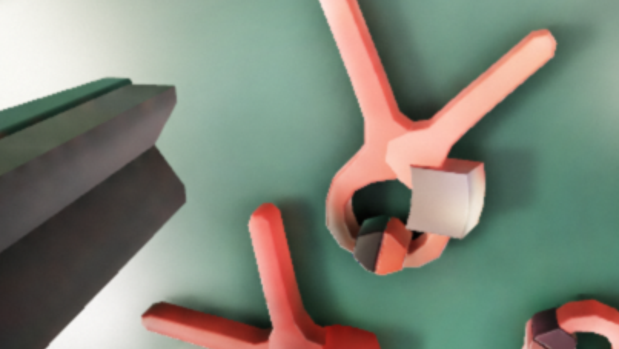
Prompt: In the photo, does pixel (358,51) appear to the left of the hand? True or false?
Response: true

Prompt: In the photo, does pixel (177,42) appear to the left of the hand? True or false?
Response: true

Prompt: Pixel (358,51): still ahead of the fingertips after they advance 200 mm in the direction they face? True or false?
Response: false

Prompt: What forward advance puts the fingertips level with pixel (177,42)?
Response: 0.107 m

